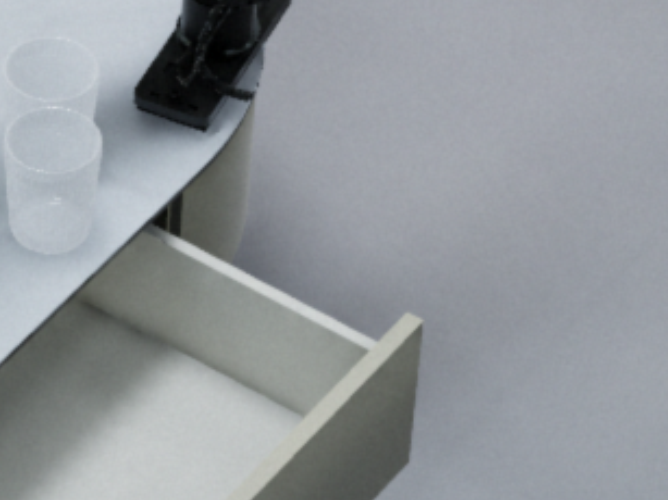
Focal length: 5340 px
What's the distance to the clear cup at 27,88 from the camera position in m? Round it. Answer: 4.4
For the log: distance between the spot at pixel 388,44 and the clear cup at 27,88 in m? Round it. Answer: 0.8
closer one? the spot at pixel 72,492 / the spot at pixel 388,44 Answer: spot at pixel 72,492
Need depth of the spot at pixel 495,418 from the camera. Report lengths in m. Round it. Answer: 4.7
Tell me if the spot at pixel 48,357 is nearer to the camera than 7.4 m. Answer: yes
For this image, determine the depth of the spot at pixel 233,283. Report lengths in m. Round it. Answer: 4.4
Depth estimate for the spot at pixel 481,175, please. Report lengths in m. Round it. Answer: 5.0
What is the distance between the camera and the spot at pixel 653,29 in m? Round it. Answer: 5.1
